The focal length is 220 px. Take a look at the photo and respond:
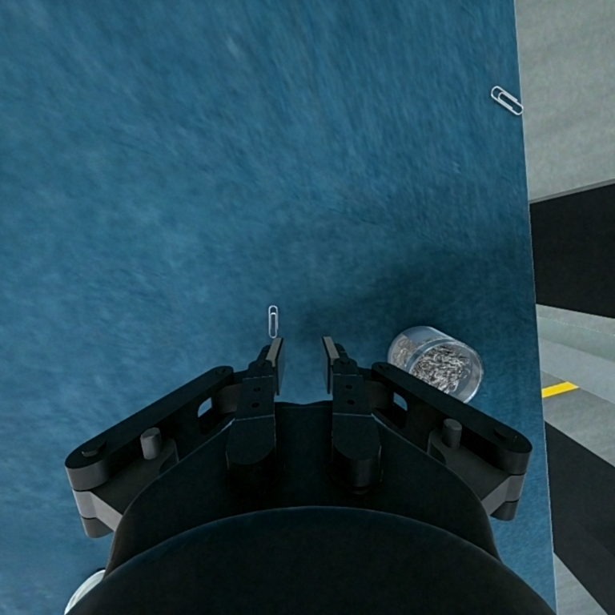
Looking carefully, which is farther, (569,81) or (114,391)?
(569,81)

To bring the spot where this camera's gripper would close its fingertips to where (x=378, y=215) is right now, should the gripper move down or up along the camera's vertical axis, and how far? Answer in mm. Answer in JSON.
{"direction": "up", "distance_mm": 105}

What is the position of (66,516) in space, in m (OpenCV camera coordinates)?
(-0.248, 0.216, 0.226)

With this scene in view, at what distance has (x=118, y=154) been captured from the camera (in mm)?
159

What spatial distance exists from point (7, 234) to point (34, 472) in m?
0.225

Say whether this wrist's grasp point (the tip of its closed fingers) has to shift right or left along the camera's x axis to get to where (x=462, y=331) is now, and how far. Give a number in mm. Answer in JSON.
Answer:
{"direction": "right", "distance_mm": 143}

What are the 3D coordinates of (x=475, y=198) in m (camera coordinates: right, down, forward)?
(0.134, -0.086, 0.175)

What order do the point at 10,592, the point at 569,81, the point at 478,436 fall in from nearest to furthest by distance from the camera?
the point at 478,436 < the point at 10,592 < the point at 569,81

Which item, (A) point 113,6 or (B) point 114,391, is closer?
(A) point 113,6

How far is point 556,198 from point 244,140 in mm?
354

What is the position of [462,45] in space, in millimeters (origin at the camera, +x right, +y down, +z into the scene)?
(108, -183, 153)

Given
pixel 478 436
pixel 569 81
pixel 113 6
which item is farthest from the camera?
pixel 569 81

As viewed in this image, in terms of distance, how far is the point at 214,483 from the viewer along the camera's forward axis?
0.054 m

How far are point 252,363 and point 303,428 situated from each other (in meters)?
0.052

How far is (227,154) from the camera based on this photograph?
0.530 ft

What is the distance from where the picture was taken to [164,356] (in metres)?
0.193

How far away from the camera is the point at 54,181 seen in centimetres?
16.1

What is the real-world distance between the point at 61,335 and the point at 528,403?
43.6 centimetres

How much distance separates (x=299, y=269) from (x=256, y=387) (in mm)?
117

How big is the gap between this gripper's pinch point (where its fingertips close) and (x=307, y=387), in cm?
6.9

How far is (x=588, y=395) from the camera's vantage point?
1.097 metres

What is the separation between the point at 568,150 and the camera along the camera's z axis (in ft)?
2.797

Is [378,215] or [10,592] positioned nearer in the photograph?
[378,215]

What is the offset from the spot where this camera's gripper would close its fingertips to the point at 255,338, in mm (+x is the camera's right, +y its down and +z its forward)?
(-42, -5, 42)

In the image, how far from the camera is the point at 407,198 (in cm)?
17.3

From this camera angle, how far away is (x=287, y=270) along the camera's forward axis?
181 mm

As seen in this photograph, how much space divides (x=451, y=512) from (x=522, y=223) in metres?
0.228
